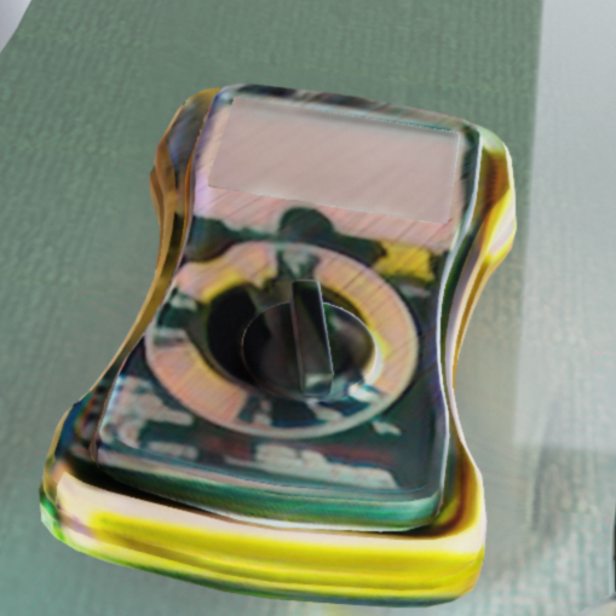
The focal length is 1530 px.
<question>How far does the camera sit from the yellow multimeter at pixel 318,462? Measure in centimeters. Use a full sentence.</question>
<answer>The camera is separated from the yellow multimeter at pixel 318,462 by 25.2 cm.</answer>
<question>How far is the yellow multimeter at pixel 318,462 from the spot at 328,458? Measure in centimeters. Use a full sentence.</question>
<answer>distance from the yellow multimeter at pixel 318,462 to the spot at 328,458 is roughly 0.2 cm</answer>
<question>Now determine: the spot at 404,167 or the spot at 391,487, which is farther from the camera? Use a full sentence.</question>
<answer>Comparing the spot at 404,167 with the spot at 391,487, the object at greater depth is the spot at 404,167.</answer>
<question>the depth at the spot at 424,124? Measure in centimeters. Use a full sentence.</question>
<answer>The spot at 424,124 is at a depth of 32.4 cm.</answer>
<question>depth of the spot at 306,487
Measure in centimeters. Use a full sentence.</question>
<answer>The range from the camera to the spot at 306,487 is 24.8 cm.</answer>
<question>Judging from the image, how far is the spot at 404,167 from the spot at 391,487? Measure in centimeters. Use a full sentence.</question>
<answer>The direct distance between the spot at 404,167 and the spot at 391,487 works out to 8.5 cm.</answer>
